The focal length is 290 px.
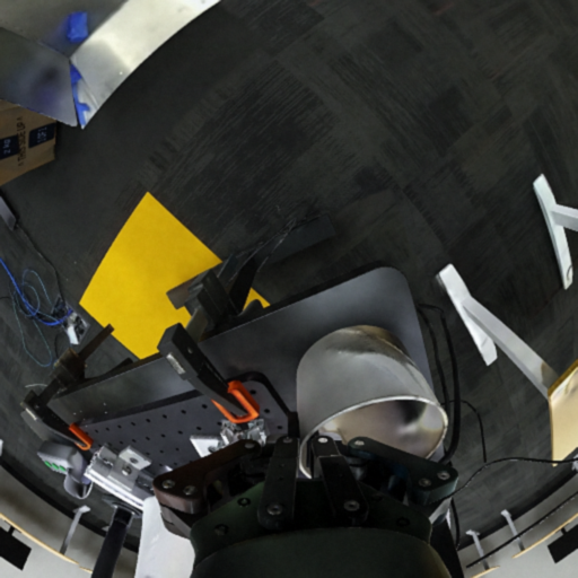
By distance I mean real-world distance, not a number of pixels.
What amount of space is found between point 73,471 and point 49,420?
0.417 feet

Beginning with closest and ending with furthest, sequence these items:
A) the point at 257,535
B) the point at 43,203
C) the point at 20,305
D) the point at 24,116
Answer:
the point at 257,535, the point at 24,116, the point at 43,203, the point at 20,305

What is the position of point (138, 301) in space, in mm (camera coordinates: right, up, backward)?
(-592, -51, -1023)

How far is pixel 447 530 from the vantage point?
0.229 metres

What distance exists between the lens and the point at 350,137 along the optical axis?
0.813m

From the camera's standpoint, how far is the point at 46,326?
3.540 feet

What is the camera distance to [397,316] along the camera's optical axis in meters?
0.213

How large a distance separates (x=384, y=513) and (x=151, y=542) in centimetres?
25.4

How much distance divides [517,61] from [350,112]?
83.8cm

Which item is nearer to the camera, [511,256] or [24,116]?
[24,116]

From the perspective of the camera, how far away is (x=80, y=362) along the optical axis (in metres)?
0.336

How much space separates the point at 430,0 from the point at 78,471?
1614 millimetres

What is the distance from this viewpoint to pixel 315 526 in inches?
2.86

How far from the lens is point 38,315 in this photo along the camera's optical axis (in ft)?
3.377

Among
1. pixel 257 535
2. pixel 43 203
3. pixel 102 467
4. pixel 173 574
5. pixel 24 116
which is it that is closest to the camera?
pixel 257 535

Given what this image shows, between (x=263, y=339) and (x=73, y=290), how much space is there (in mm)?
1204

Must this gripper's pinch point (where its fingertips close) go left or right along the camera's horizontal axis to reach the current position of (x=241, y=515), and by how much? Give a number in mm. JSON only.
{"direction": "left", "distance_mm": 25}

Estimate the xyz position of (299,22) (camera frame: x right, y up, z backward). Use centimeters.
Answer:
(3.5, 87.2, -65.2)

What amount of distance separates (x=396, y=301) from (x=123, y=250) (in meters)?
1.024

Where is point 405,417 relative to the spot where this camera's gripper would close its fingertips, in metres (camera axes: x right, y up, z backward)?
(0.081, -0.007, -0.016)

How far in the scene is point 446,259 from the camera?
969mm

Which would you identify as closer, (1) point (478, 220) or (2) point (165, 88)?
(2) point (165, 88)

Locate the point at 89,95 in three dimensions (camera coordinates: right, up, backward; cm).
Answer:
(-70.5, 68.5, -67.9)

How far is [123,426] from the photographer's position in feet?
0.848

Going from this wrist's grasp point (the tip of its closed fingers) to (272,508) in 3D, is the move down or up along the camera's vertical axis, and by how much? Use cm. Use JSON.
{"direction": "up", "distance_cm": 1.8}

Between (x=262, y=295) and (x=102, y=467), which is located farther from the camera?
(x=262, y=295)

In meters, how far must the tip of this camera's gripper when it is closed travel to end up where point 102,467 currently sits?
0.277
